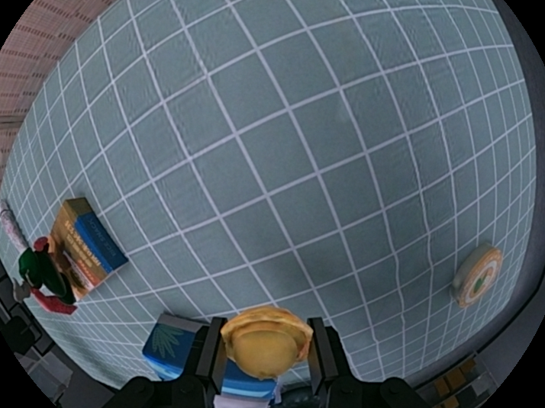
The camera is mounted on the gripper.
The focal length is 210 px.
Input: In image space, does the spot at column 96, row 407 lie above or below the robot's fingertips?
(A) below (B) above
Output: A
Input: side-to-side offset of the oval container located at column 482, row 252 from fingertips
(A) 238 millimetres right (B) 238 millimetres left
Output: A
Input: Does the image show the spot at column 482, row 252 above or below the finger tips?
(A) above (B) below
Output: A
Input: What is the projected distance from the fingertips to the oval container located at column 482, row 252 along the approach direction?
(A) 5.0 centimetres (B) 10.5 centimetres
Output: A
